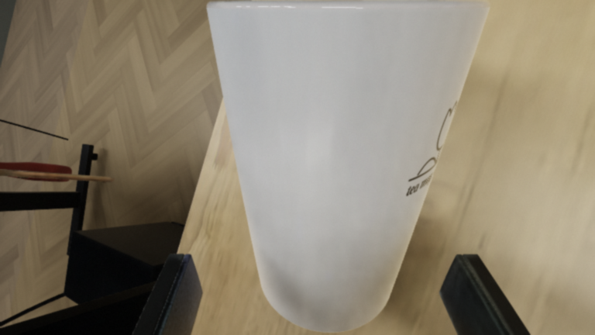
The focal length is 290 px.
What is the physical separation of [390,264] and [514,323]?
42 millimetres

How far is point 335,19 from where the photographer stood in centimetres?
6.0

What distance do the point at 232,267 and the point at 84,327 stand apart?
1.290 feet

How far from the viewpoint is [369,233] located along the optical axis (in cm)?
9.4

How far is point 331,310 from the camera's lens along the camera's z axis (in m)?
0.117

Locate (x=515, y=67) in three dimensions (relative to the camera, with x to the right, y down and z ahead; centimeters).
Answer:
(11.1, -5.1, 14.9)

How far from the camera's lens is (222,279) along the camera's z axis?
22.9cm

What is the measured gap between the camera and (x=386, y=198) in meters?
0.088

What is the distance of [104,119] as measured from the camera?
1579 mm

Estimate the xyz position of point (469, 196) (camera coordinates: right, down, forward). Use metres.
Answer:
(0.091, 0.015, 0.154)

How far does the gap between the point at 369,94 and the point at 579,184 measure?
0.431 feet

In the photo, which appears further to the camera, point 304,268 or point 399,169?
point 304,268

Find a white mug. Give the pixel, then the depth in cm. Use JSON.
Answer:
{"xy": [310, 109], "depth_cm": 7.2}

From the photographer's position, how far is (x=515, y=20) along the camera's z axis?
151 millimetres

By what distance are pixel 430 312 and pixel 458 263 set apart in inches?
3.31

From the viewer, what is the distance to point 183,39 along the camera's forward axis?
132.0cm

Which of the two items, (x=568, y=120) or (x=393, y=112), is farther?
(x=568, y=120)

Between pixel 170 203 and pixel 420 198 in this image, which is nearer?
pixel 420 198
